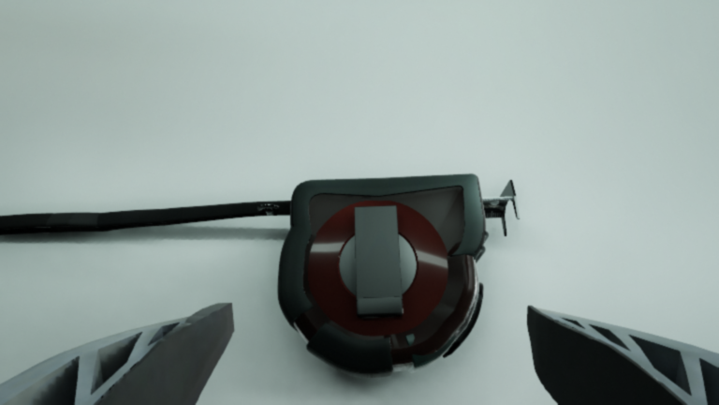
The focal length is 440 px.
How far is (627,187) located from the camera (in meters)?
0.24

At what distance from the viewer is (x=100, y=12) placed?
30.2cm

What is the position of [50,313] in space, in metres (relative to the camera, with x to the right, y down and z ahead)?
(-0.154, 0.055, 0.220)

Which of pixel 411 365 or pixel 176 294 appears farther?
pixel 176 294

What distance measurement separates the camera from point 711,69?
266 mm

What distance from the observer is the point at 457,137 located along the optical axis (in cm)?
25.3

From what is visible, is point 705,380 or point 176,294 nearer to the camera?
point 705,380

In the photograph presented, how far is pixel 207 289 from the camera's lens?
222 millimetres

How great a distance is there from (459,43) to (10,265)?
28.3 centimetres

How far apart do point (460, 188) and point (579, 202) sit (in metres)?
0.08

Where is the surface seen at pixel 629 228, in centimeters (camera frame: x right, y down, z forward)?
(13.9, 1.3, 22.7)

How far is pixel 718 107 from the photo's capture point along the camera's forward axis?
10.03 inches

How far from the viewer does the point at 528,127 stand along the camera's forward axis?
25.4 cm

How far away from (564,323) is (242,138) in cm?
20.5

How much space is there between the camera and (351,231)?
187 millimetres

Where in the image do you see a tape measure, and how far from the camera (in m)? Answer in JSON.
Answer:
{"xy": [375, 316], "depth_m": 0.170}

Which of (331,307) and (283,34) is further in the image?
(283,34)

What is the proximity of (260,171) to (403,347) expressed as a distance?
0.427 ft
